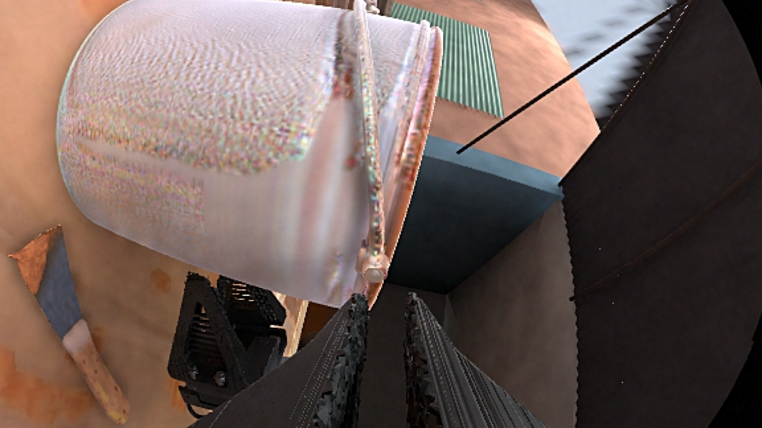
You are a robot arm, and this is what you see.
- Do the fingers need to come up or go down in the wrist cam's view to aim at the surface at column 121, row 194?
= up
- What's the left-right and up-down distance between where the gripper is pointing and the white bucket at column 293, row 175 (cm)? A rough figure will do. Digits only. Positive means right and down.
= (-3, -4)
- tell me up or down in the wrist image to point at the surface at column 106, row 171
= up
- Say whether the arm needs to shift left or right to align with the surface at column 106, row 171.
= left
